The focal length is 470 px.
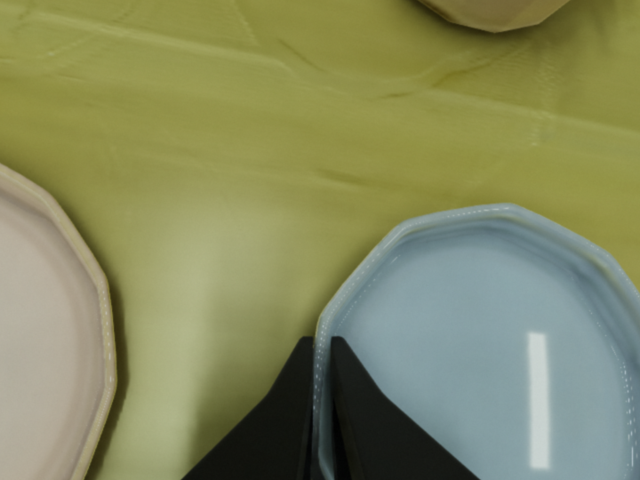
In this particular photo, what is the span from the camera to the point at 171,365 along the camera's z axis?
0.495ft

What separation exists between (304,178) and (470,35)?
10.4 centimetres

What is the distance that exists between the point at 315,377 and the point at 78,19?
158mm

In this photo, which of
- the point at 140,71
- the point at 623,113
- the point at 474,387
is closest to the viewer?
the point at 474,387

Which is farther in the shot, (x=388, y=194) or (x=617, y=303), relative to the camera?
(x=388, y=194)

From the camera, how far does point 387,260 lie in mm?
136

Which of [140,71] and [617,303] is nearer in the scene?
[617,303]

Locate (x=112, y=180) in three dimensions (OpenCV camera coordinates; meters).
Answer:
(-0.072, -0.021, 0.162)

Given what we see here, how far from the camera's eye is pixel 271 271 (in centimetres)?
16.5

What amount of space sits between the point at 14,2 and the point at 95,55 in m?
0.035

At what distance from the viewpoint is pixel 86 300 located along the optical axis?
0.490 feet

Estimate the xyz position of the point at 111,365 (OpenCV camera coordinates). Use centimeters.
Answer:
(-5.8, 3.5, 13.0)

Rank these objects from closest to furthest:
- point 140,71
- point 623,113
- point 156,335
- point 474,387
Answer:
1. point 474,387
2. point 156,335
3. point 140,71
4. point 623,113

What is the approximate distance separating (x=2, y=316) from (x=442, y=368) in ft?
0.436

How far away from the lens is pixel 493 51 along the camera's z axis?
0.688 ft

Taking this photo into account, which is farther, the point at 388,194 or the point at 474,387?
the point at 388,194

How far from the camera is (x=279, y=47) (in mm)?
188

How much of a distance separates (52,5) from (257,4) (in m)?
0.077

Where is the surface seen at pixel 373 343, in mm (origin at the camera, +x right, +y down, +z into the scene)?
(15, 29, 129)

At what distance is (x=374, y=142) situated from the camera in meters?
0.186

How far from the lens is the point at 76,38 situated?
0.172 meters

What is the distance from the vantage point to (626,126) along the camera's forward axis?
0.703ft

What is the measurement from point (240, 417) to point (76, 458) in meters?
0.049
